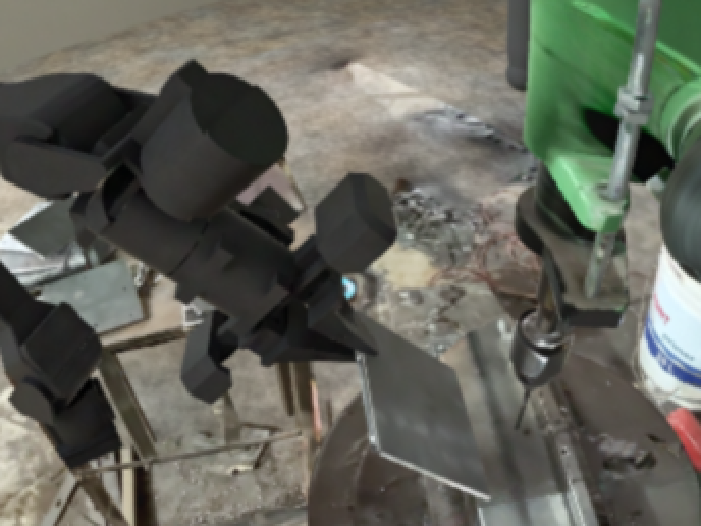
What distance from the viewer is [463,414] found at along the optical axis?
1.616 ft

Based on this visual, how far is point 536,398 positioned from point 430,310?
0.175 m

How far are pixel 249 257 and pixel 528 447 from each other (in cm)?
29.1

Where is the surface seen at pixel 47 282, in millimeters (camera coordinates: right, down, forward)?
(-409, 25, 809)

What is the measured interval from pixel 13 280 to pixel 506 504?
0.447 metres

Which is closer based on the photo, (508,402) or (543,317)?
(543,317)

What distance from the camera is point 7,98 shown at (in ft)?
1.110

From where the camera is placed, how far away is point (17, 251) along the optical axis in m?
0.838

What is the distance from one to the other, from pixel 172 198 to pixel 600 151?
218mm

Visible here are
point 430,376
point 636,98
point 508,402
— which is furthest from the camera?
point 508,402

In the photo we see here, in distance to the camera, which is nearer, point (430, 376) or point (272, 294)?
point (272, 294)

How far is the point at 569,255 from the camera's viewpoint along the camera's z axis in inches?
13.51

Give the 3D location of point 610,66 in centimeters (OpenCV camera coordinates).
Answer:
(12.4, -9.1, 27.9)

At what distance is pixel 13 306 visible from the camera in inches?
19.42

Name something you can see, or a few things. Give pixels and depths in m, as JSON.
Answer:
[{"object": "square grey metal plate", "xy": [400, 388], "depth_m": 0.445}, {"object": "drill spindle", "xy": [561, 241], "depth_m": 0.353}]

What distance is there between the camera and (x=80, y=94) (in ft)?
1.105

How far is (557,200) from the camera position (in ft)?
1.141

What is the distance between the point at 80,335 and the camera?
0.523 m
